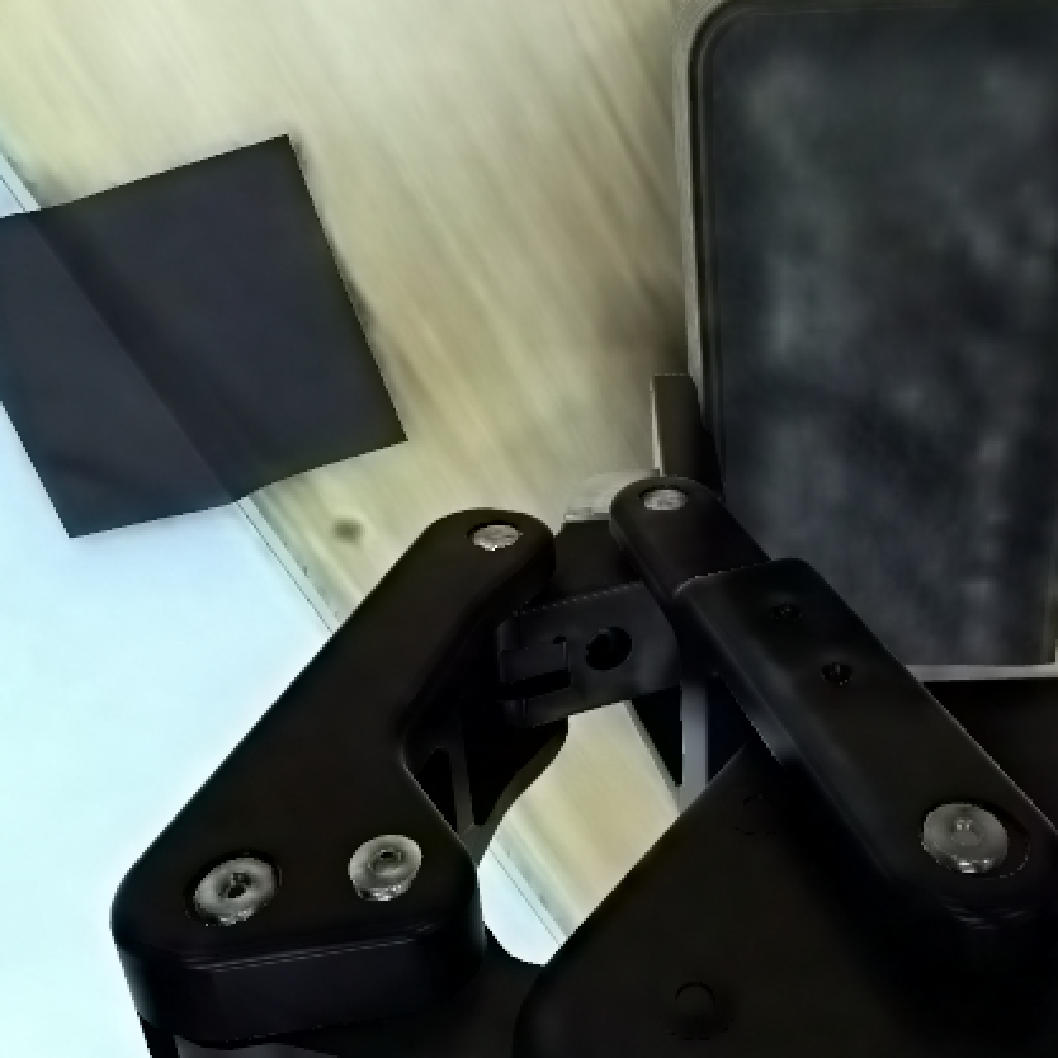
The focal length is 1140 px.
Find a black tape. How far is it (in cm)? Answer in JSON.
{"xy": [135, 333], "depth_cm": 16.3}
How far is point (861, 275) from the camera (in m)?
0.136
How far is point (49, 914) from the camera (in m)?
0.208
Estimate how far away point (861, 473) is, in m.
0.148
